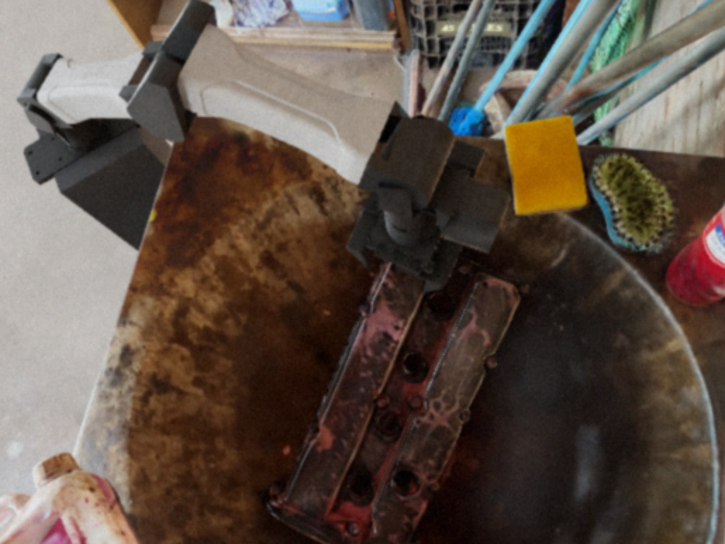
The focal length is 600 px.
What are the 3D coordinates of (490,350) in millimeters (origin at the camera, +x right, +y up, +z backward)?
(156, -96, -755)

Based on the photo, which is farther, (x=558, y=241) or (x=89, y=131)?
(x=89, y=131)

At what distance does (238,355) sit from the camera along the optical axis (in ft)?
2.790

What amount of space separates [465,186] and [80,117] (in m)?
0.476

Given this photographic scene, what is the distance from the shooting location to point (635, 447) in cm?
70.8

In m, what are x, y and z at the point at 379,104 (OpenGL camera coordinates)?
(0.014, 0.144, -0.528)

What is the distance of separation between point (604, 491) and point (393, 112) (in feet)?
1.688

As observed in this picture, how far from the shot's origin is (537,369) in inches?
33.20

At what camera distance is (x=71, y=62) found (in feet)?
2.274

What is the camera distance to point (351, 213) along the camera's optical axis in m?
0.816

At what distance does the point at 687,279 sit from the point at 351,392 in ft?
1.276

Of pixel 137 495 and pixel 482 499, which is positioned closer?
pixel 137 495

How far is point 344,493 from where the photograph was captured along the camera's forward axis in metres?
0.809

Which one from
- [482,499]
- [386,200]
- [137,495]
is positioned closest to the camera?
[386,200]

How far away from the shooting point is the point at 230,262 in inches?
31.07

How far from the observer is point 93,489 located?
23.51 inches

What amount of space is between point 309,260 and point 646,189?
0.425 meters
